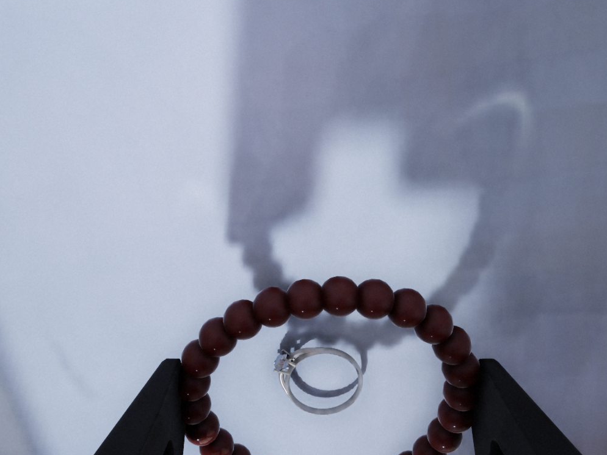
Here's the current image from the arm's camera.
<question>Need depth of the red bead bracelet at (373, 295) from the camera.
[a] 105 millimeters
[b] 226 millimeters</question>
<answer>a</answer>
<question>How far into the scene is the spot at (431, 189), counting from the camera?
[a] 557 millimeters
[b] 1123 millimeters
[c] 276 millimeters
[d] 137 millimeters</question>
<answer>d</answer>
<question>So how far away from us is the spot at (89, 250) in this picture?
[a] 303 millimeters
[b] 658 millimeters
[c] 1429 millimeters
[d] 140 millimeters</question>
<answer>d</answer>
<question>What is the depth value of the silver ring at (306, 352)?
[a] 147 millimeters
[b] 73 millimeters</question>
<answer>a</answer>
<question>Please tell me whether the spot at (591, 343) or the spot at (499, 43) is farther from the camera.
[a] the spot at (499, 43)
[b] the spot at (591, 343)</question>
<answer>b</answer>
